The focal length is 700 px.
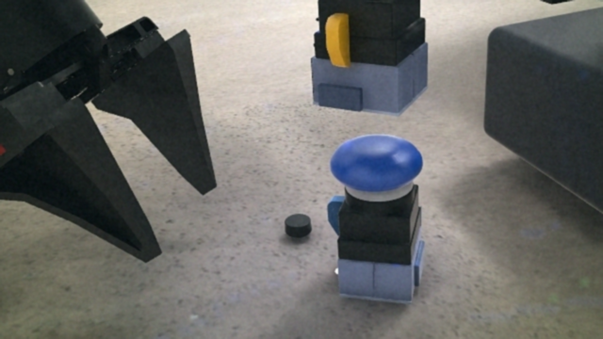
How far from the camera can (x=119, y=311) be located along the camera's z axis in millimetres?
330

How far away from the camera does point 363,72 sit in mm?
273

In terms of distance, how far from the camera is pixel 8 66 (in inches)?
11.80

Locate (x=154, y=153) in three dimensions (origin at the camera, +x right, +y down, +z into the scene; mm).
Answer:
(-102, -11, 483)

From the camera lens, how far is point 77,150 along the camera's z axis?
273mm

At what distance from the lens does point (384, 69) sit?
268 millimetres

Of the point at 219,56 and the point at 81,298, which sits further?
the point at 219,56

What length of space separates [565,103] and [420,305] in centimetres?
12.3

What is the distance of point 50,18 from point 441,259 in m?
0.214

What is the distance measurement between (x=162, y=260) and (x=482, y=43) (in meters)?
0.398

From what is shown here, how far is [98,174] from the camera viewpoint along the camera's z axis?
28.3 cm

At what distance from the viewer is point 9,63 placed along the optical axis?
0.981 ft

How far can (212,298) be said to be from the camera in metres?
0.334

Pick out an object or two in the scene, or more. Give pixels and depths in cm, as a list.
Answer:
- black cap (301, 224): 36.9 cm

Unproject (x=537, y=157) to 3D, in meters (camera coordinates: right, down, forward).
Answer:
(0.126, -0.006, 0.374)

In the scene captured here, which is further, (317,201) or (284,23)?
(284,23)

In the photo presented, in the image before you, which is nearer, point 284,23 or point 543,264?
point 543,264

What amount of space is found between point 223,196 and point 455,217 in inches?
5.41
